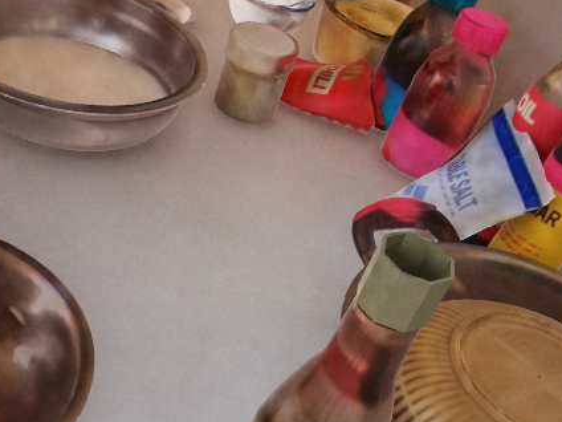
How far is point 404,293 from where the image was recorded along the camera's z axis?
257 mm

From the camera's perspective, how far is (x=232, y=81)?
0.794m

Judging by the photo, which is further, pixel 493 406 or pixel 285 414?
pixel 493 406

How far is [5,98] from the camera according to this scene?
62.0 cm

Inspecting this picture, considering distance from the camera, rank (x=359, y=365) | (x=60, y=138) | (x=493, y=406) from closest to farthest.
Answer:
(x=359, y=365) < (x=493, y=406) < (x=60, y=138)

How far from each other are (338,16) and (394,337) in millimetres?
692

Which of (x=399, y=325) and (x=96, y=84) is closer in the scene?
(x=399, y=325)

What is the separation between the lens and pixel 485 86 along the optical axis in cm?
77.3

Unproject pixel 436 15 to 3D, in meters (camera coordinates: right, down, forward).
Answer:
(0.151, -0.188, 0.826)

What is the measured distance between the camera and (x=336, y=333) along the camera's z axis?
0.934 ft

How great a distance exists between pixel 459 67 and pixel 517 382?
1.216 ft

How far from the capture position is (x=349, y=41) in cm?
91.9

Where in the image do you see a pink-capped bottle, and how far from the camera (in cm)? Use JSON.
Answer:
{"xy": [432, 120], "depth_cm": 78.5}

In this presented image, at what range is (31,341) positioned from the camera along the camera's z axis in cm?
46.1

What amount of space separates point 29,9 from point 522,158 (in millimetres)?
481

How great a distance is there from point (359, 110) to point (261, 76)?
0.119 m

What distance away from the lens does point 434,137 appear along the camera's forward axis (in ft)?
2.601

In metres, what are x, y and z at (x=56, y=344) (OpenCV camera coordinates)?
(-0.132, 0.078, 0.449)
